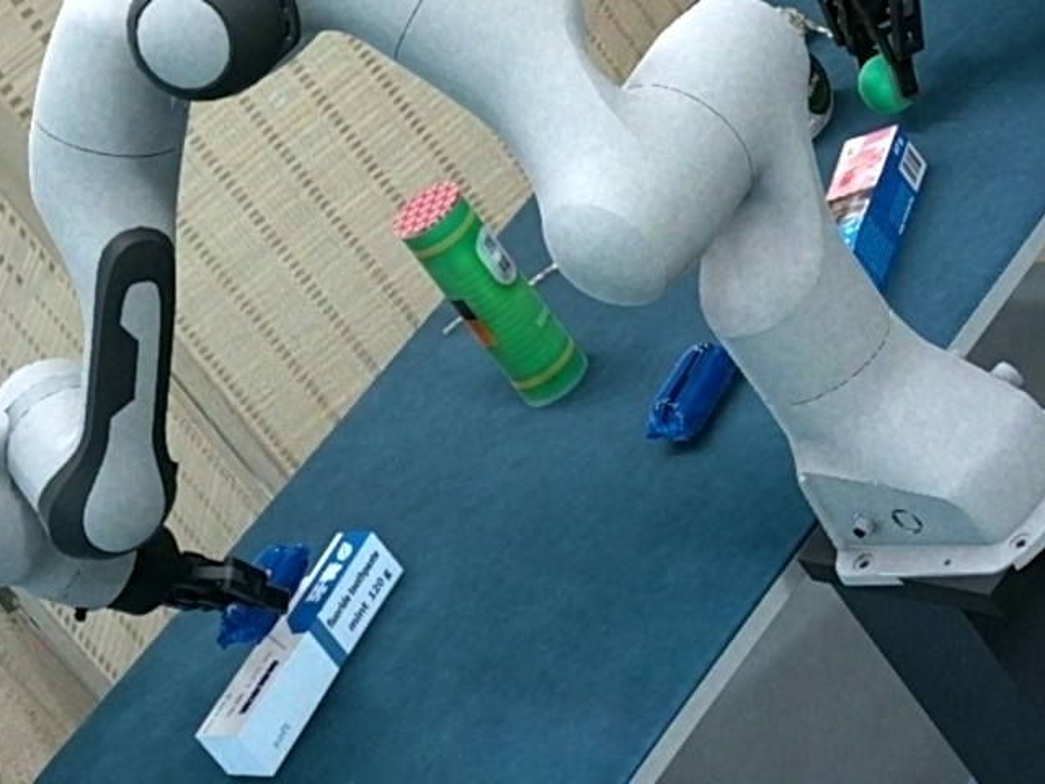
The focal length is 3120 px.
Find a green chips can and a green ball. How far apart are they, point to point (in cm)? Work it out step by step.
Green chips can: pixel (493, 289), depth ≈ 264.9 cm
Green ball: pixel (871, 87), depth ≈ 269.2 cm
Offset across the image ≈ 36.8 cm
Depth offset = 269.2 - 264.9 = 4.3 cm
Straight-line distance = sqrt(offset across the image^2 + depth offset^2) = sqrt(36.8^2 + 4.3^2) = 37.1 cm
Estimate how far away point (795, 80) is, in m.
2.13
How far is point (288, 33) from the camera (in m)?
2.10
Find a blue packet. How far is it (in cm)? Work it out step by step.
Location: (240, 623)
Opposite edges: (218, 624), (268, 635)
Size in pixels = sqrt((268 - 218)^2 + (635 - 624)^2) = 51 px
Physical size ≈ 4.0 cm
Depth = focal length * physical size / size in pixels = 3120 * 4.0 / 51 = 244.7 cm
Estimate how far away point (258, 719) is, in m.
2.48
